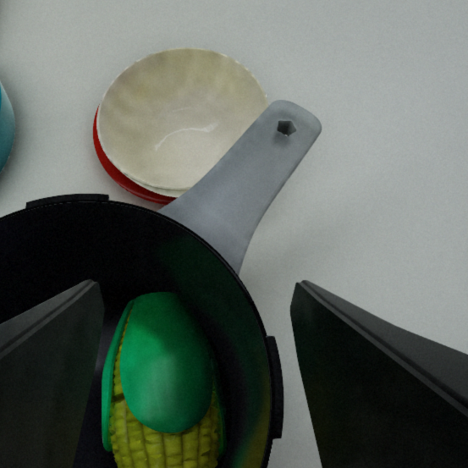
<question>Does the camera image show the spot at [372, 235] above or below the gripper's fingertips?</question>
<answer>Above.</answer>
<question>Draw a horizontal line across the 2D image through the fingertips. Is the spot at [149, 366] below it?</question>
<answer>Yes.</answer>
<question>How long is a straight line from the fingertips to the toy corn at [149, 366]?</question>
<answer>6.8 cm.</answer>
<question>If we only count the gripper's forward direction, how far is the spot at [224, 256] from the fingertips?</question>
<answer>3.6 cm.</answer>
